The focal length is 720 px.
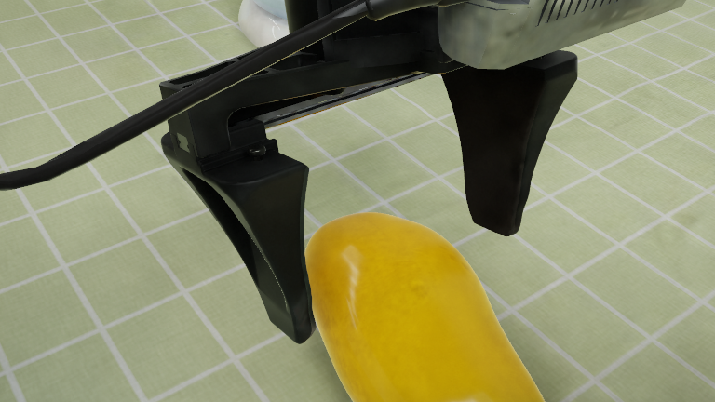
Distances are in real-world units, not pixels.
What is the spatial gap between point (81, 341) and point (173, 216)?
8.7 cm

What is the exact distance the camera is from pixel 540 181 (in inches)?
16.01

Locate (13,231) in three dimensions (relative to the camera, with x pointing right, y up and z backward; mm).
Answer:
(-172, -15, -360)

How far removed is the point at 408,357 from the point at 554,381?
8.7cm

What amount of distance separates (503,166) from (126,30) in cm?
36.6

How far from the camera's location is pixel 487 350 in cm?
24.9

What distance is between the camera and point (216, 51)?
1.696 ft

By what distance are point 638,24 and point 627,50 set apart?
5.1 centimetres

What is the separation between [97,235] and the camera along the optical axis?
0.360 metres

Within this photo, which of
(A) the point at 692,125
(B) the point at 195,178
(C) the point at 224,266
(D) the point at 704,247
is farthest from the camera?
(A) the point at 692,125

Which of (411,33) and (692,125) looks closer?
(411,33)

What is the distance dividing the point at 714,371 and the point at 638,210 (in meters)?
0.107

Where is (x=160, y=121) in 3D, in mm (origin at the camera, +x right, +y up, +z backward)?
(-39, 16, -143)

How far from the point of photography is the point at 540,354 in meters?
0.310

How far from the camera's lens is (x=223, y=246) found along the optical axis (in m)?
0.357

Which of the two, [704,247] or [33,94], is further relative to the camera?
[33,94]

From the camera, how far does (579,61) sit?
52.0 cm

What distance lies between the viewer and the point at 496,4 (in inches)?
5.86

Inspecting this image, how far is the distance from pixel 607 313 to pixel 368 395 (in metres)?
0.138

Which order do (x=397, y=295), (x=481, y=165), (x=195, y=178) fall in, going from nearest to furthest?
(x=195, y=178), (x=397, y=295), (x=481, y=165)

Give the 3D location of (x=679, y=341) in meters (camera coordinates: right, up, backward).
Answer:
(0.142, -0.062, -0.319)

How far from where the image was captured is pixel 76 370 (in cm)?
29.5

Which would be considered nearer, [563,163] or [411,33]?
[411,33]
